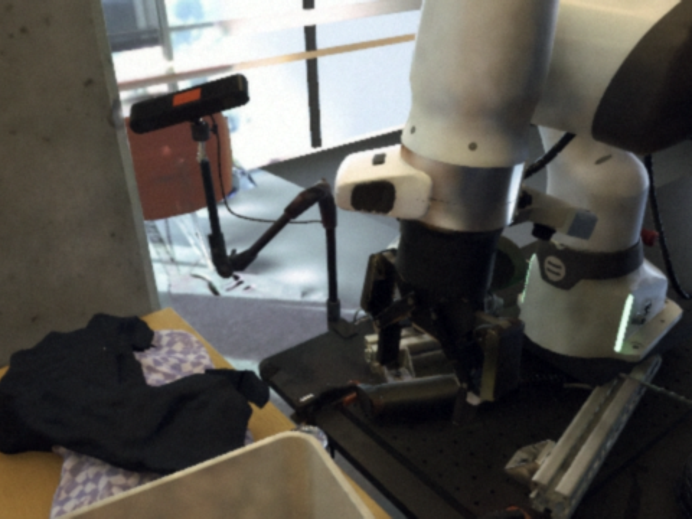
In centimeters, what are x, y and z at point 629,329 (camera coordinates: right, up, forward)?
(35.4, -8.8, 81.0)

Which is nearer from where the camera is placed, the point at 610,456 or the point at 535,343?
the point at 610,456

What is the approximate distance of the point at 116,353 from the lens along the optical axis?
0.814 m

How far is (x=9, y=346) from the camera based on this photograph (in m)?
0.933

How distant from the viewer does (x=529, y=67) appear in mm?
384

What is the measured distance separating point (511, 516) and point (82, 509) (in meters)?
0.401

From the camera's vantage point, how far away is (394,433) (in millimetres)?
773

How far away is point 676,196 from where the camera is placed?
56.72 inches

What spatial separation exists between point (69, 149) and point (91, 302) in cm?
24.8

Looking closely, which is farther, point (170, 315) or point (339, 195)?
point (170, 315)

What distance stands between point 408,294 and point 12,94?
0.640 meters

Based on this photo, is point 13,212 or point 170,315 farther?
point 170,315

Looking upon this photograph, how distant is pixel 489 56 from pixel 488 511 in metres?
0.483

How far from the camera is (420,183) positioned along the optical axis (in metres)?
0.422

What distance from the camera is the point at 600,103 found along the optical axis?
42.3 centimetres

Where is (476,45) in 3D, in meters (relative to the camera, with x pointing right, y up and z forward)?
(0.076, 0.125, 0.375)

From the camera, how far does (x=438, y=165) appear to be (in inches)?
16.28
